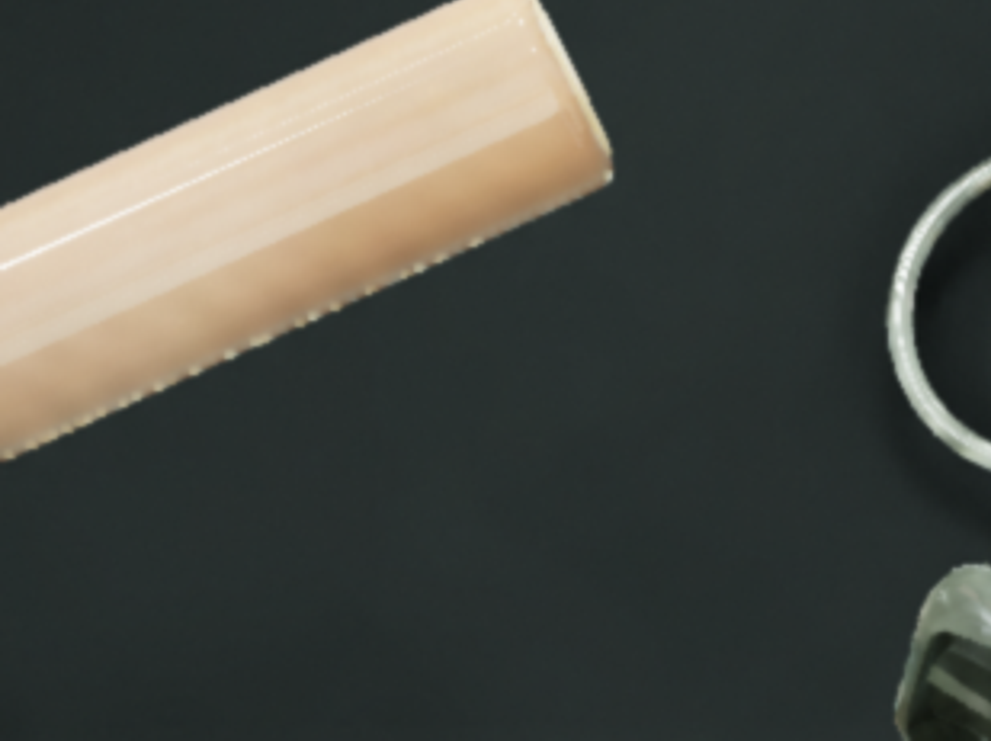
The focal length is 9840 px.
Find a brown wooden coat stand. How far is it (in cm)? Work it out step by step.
Pixel: (354, 213)
Endpoints: (217, 109), (313, 320)
Size in pixels = sqrt((313 - 217)**2 + (320 - 109)**2) = 232 px
Physical size ~ 1.7 cm
Distance from the camera = focal length * physical size / size in pixels = 9840 * 1.7 / 232 = 72.1 cm
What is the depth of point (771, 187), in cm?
130.6
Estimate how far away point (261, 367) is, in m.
1.302
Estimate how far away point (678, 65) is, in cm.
131.5
